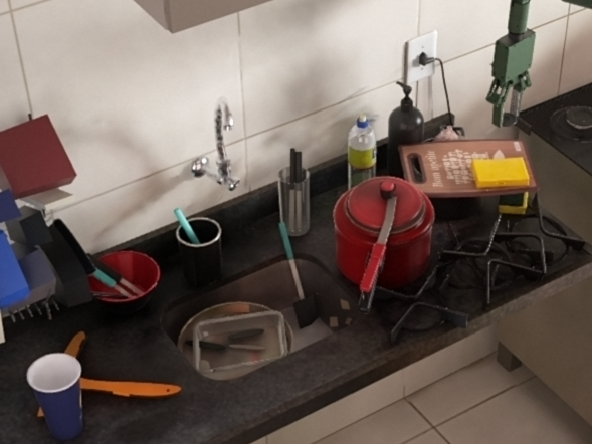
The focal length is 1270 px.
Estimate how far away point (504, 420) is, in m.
3.734
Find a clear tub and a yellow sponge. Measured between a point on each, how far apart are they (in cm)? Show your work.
Clear tub: pixel (204, 367), depth ≈ 272.7 cm
Yellow sponge: pixel (485, 169), depth ≈ 289.3 cm
Difference across the image ≈ 76.5 cm
Depth difference = 289.3 − 272.7 = 16.6 cm
Distance = √(difference across the image² + depth difference²) = √(76.5² + 16.6²) = 78.3 cm
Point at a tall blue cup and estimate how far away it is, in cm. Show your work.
Location: (58, 373)
Edge pixels: (53, 353), (55, 437)
Size in pixels = √((55 − 53)² + (437 − 353)²) = 84 px
Real size ≈ 17.2 cm
Distance = focal length × real size ÷ size in pixels = 1270 × 17.2 ÷ 84 = 260.0 cm
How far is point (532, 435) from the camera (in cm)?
368.9
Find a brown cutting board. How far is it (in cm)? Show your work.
Location: (453, 158)
Edge pixels: (403, 170), (532, 165)
Size in pixels = √((532 − 403)² + (170 − 165)²) = 129 px
Real size ≈ 30.1 cm
Distance = focal length × real size ÷ size in pixels = 1270 × 30.1 ÷ 129 = 296.3 cm
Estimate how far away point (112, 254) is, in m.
2.788
